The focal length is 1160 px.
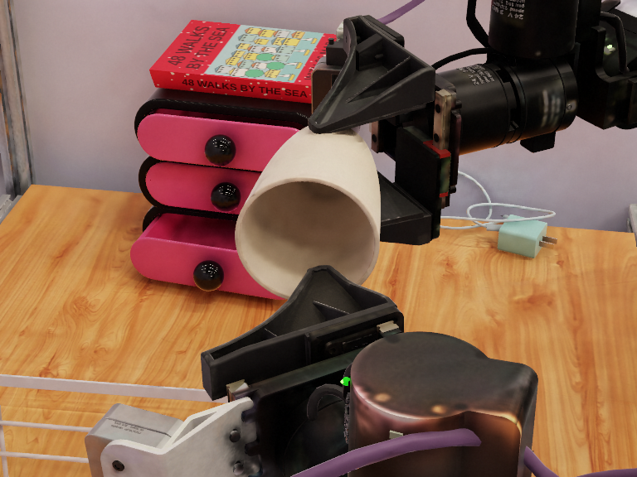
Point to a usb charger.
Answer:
(511, 239)

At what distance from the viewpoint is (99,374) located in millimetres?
1065

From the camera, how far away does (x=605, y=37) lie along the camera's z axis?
774 millimetres

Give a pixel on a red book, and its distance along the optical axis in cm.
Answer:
[188, 60], 117.9 cm

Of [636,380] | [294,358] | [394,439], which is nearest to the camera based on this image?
[394,439]

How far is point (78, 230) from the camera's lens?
4.241 feet

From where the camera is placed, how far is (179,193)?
118.9cm

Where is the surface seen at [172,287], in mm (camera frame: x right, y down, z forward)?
(-150, 51, 1193)

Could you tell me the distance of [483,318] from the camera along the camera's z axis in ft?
3.771

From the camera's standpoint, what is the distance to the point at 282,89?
113.6 centimetres

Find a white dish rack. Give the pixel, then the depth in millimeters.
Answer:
(41, 382), 863 millimeters

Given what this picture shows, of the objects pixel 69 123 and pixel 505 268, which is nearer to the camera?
pixel 505 268

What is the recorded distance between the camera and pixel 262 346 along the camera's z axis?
0.543 metres

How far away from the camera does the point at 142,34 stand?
132.1 cm

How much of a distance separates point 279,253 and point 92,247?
2.065 feet

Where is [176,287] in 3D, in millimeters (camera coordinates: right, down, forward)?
(-146, 51, 1193)

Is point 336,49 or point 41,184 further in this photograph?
point 41,184

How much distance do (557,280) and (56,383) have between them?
0.568 m

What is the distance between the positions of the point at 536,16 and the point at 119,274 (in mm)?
616

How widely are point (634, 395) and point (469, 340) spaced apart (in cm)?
16.3
